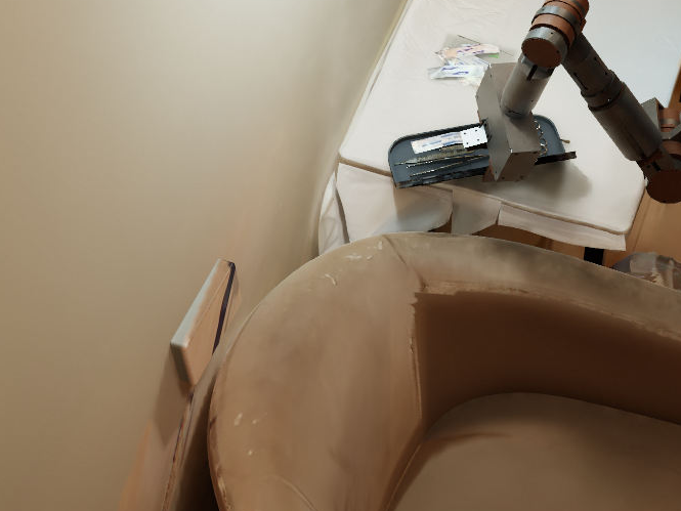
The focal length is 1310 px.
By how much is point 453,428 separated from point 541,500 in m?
0.185

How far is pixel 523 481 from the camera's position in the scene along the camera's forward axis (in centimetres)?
205.4

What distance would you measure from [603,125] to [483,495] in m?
0.619

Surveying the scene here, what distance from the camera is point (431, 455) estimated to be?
210.5 cm

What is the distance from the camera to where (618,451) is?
2.088 meters

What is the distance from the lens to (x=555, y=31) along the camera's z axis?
1.663 meters

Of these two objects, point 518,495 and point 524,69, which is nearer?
point 524,69

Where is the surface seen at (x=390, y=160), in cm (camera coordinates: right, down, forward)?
(7.8, -14.9, 205.3)

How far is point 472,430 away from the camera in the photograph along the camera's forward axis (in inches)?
83.61

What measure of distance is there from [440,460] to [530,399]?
0.188m

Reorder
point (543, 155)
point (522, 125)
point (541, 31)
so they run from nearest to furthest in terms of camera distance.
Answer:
1. point (541, 31)
2. point (522, 125)
3. point (543, 155)

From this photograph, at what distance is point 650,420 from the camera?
213.1 cm

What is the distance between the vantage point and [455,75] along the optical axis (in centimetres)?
215.3

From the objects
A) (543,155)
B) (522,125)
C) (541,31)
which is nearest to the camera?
(541,31)

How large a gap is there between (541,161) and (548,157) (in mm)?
12

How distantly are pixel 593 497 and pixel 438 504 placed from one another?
0.234 metres

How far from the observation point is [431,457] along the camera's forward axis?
6.899ft

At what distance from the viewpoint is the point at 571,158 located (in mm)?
1944

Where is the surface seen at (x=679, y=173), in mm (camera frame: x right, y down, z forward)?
(466, -113, 1828)

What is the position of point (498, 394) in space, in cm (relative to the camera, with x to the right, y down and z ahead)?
(25.7, 22.7, 217.2)

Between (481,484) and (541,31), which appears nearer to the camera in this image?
(541,31)

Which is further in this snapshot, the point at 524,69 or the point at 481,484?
the point at 481,484

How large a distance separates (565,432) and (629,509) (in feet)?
0.521
